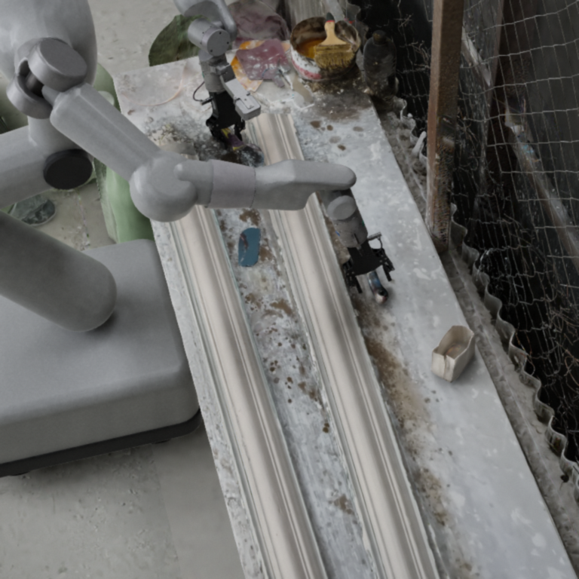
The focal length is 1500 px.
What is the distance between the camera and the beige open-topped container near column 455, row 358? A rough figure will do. 2.8 m from the camera.
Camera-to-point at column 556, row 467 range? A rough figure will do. Roughly 2.9 m from the viewpoint.
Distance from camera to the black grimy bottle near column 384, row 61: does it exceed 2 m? yes
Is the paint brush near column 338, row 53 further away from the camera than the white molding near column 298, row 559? yes
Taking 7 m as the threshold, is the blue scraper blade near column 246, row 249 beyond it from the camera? no
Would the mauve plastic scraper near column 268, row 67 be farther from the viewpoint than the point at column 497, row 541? yes
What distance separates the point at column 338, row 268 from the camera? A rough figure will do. Estimated at 3.1 m.
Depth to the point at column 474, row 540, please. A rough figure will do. Somewhere near 2.7 m.
